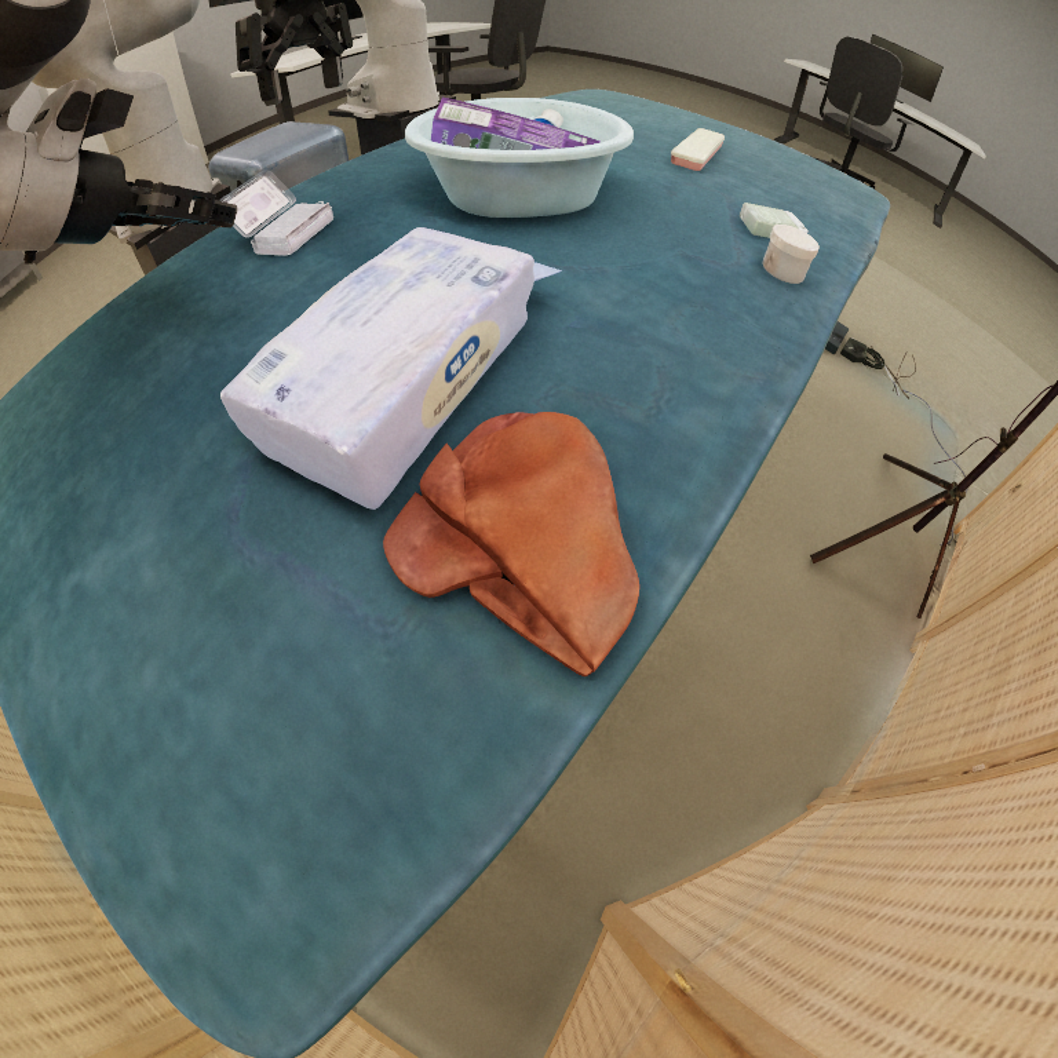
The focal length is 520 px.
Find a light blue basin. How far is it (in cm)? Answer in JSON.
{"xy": [542, 182], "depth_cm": 44.7}
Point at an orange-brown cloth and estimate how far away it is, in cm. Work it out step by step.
Location: (564, 564)
Edge pixels: (426, 469), (637, 576)
Apparent size = sqrt((637 - 426)^2 + (576 - 469)^2) = 237 px
True size: about 13.5 cm
Distance from the camera = focal length * true size / apparent size = 520 * 13.5 / 237 = 29.6 cm
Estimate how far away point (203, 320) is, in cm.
41.5
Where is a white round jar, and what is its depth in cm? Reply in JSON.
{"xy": [773, 258], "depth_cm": 45.0}
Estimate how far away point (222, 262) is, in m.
0.470
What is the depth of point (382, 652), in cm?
26.8
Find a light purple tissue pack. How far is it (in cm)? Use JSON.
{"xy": [426, 354], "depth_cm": 28.0}
